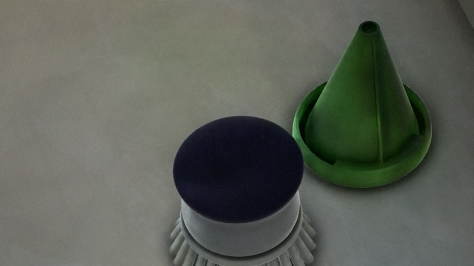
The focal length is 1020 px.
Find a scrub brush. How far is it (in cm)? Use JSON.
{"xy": [239, 174], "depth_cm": 43.8}
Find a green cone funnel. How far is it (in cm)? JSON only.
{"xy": [392, 122], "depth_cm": 50.7}
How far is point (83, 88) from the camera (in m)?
0.58
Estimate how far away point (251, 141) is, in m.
0.45
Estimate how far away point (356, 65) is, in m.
0.49
